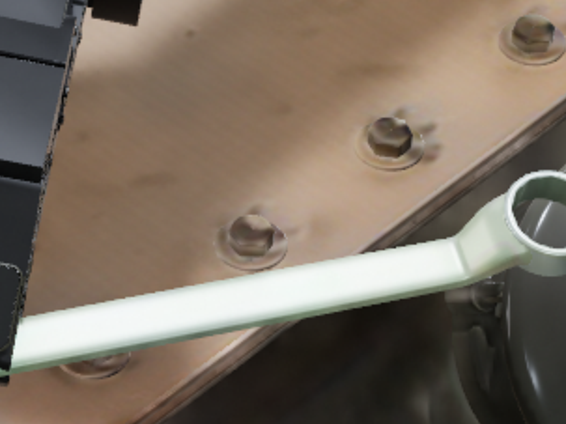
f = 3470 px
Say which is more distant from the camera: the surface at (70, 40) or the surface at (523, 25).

surface at (523, 25)

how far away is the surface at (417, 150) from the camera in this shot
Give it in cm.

121.3

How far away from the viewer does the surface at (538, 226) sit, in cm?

119.7

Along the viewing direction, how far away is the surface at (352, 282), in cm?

87.0

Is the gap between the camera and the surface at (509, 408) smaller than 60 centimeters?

no

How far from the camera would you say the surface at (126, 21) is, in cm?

94.5

